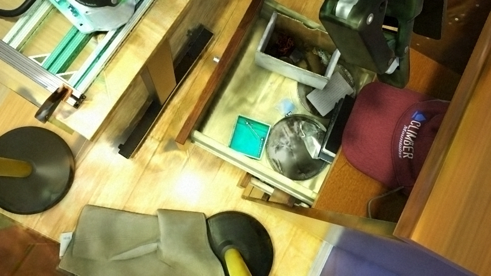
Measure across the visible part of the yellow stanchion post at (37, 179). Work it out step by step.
Real size ≈ 35.1 cm
Edge pixels: (37, 126), (37, 213)
Size in pixels = 213 − 126 = 87 px
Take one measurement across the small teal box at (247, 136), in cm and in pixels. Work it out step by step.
Real size ≈ 6.8 cm
Edge pixels: (232, 132), (265, 142)
Size in pixels = √((265 − 232)² + (142 − 132)²) = 34 px
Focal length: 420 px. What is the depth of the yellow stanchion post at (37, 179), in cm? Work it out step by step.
Depth = focal length × real size / size in pixels = 420 × 35.1 / 87 = 169.4 cm
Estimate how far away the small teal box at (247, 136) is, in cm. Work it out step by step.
Depth = focal length × real size / size in pixels = 420 × 6.8 / 34 = 84.0 cm
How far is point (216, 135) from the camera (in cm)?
82.5
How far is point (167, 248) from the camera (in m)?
1.613
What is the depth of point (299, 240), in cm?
179.1
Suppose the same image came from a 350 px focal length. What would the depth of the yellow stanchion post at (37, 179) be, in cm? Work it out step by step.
Depth = focal length × real size / size in pixels = 350 × 35.1 / 87 = 141.2 cm
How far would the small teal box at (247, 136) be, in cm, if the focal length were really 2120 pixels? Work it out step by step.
Depth = focal length × real size / size in pixels = 2120 × 6.8 / 34 = 424.0 cm
